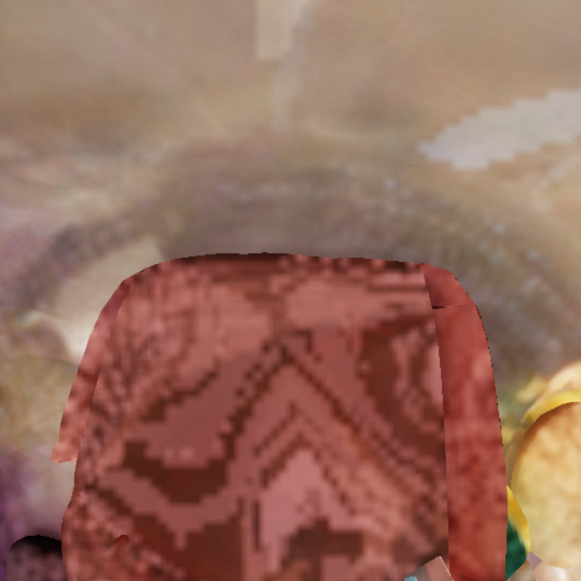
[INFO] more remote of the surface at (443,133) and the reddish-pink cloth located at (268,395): the surface at (443,133)
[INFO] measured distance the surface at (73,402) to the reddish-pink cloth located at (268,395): 56 mm
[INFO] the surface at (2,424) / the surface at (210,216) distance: 224 mm
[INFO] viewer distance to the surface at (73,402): 78 mm
